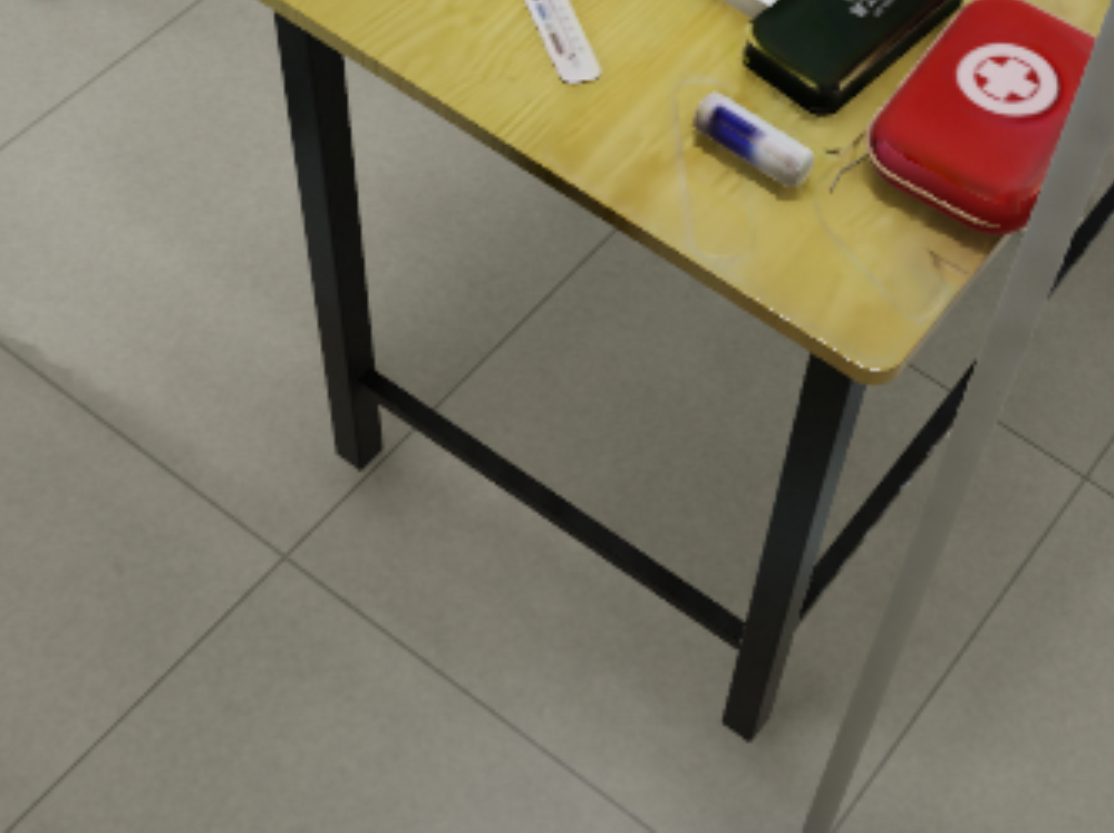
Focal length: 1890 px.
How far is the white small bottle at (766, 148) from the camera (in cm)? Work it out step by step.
True span ~ 8.9 cm
Edge pixels: (699, 105), (808, 175)
Span in pixels = sqrt((808 - 699)**2 + (175 - 105)**2) = 130 px
Depth = focal length * true span / span in pixels = 1890 * 8.9 / 130 = 129.4 cm
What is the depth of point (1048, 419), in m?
2.102
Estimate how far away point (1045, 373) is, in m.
2.138
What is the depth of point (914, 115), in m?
1.287
